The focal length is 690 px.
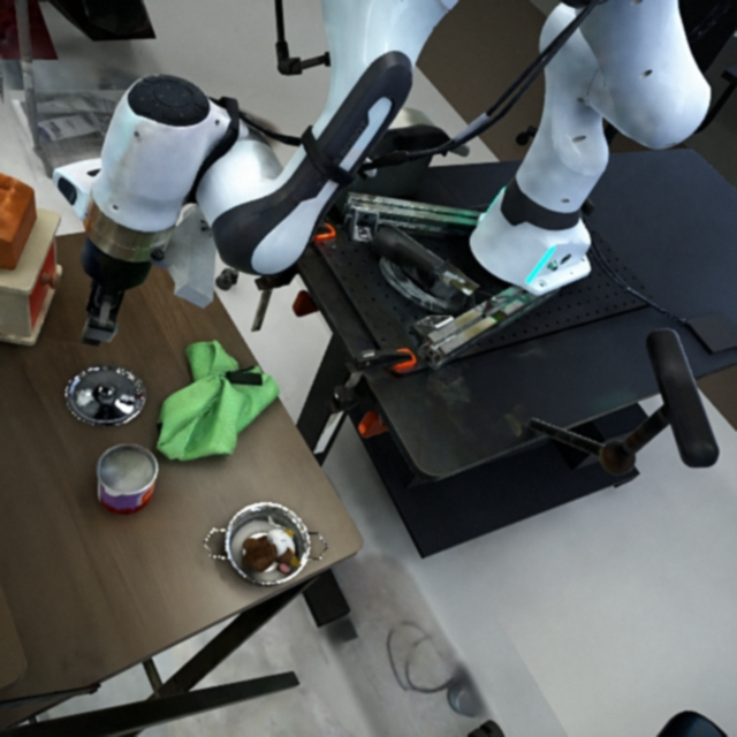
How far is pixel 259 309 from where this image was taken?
1.18 m

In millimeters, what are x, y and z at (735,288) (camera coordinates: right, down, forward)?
(752, -164, 1405)

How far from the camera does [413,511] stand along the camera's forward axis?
5.172 ft

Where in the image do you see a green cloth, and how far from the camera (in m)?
(213, 431), 0.865 m

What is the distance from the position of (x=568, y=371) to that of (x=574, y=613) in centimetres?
90.5

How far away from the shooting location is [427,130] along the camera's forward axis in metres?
1.12

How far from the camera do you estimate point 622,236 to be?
1.40 m

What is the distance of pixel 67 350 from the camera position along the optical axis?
3.014 feet

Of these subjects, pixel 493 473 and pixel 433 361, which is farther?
pixel 493 473

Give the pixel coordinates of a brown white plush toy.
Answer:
(276,542)

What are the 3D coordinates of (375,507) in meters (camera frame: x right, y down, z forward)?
(0.019, 0.354, 1.746)

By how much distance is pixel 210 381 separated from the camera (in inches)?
36.13

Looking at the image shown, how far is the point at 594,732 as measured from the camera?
1.56m

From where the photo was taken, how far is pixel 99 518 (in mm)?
796

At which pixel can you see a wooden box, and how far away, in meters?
(32,302), 0.880 meters

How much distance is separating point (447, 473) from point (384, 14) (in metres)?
0.56

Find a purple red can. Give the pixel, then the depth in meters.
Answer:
(122, 504), 0.786 meters

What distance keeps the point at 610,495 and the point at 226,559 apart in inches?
59.66

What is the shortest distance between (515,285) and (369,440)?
67.3 cm

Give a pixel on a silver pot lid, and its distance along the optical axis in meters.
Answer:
(88, 397), 0.883 meters

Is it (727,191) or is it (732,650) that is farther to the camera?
(732,650)
